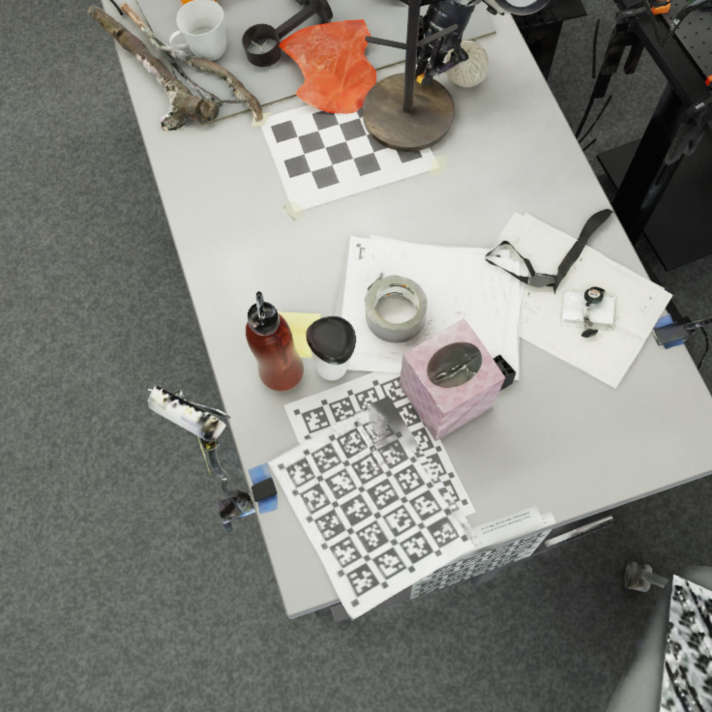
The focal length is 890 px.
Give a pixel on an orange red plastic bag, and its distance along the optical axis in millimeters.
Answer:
[334, 55], 1676 millimeters

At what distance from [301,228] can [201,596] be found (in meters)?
0.956

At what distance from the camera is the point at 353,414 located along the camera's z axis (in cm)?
143.7

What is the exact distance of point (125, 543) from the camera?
83.04 inches

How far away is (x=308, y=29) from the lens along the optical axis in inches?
66.66

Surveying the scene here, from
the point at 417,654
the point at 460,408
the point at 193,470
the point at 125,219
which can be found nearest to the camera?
the point at 460,408

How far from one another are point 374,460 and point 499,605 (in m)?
0.809

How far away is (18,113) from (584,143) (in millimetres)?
1636

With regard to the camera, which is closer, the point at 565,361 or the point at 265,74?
the point at 565,361

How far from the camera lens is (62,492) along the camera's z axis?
2.159 metres

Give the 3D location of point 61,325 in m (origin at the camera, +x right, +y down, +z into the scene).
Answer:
(-0.773, -0.080, 2.331)

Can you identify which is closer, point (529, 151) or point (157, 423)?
point (529, 151)

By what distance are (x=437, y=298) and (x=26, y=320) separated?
130.3cm

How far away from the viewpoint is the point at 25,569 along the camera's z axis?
2090 mm

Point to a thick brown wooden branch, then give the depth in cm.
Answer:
(188, 104), 162.9 cm

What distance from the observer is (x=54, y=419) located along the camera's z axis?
87.87 inches

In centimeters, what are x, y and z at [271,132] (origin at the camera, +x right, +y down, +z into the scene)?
(-15.7, -41.6, 165.3)

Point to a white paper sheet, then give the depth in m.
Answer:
[540, 323], 1.495 m

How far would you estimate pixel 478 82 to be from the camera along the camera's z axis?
5.452 feet

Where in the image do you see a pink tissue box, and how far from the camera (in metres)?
(433, 374), 1.324 metres

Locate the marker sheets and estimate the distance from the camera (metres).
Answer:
[341, 482], 1.396 metres

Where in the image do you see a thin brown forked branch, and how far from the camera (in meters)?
[208, 68], 1.687 meters

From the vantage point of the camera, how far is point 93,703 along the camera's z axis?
197.4 cm
